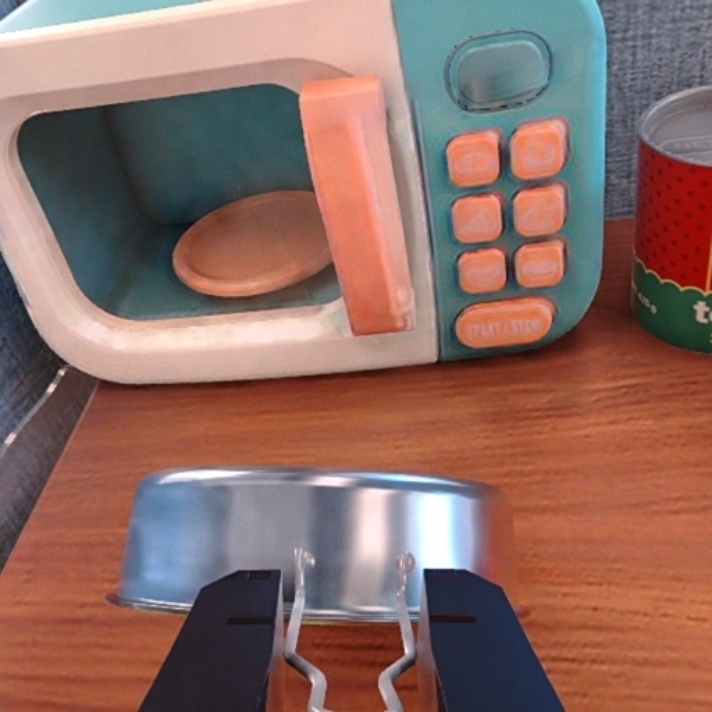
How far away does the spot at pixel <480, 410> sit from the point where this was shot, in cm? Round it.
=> Estimated at 31 cm.
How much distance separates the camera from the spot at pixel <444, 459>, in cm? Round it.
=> It's about 30 cm away.
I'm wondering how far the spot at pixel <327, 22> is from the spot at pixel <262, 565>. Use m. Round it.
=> I get 0.17 m.
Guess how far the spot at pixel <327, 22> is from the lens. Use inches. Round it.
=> It's 10 in away.
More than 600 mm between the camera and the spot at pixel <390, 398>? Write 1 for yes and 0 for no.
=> 0
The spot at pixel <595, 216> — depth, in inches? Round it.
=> The camera is 11 in from the spot at pixel <595, 216>.
